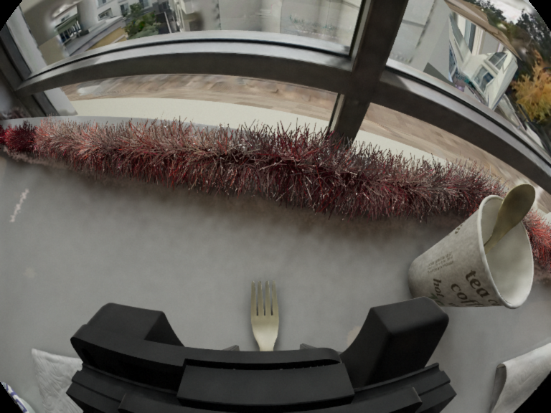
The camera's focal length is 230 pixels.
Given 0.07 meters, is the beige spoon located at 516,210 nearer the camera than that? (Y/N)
N
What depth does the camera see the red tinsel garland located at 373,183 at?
0.214 meters
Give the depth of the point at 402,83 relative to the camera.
0.273 meters
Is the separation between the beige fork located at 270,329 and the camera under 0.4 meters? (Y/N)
Y
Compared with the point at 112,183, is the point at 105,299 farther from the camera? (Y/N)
N
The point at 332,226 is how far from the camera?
0.226 meters
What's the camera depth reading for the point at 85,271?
0.187 meters
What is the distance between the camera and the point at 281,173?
0.219 meters
